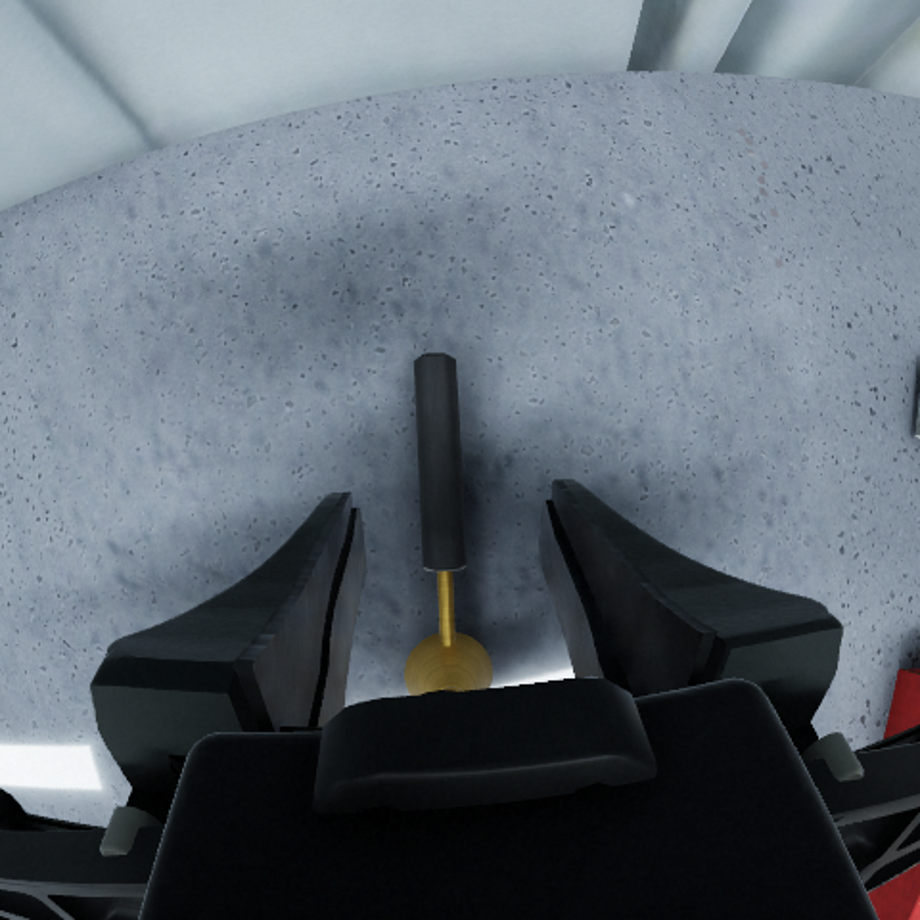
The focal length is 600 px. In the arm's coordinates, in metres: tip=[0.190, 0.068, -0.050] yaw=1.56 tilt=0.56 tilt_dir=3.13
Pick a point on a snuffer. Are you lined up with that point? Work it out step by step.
Snuffer: at (443, 516)
Where the gripper would land: (448, 523)
Offset right in the image ~ -0.001 m
Offset up in the image ~ 0.002 m
Image right, in the arm's axes = (cos(yaw), sin(yaw)) = (cos(1.56), sin(1.56)) = (0.011, 1.000)
Image up, in the arm's axes = (-sin(yaw), cos(yaw)) = (-1.000, 0.011)
Move = offset right * image right + offset up * image up = -0.001 * (0.011, 1.000) + 0.002 * (-1.000, 0.011) = (-0.002, -0.001) m
New position = tip + move = (0.190, 0.068) + (-0.002, -0.001) = (0.188, 0.067) m
Distance to move = sqrt((-0.002)**2 + (-0.001)**2) = 0.002 m
Lined up (within 0.02 m)? 0.002 < 0.02, so yes
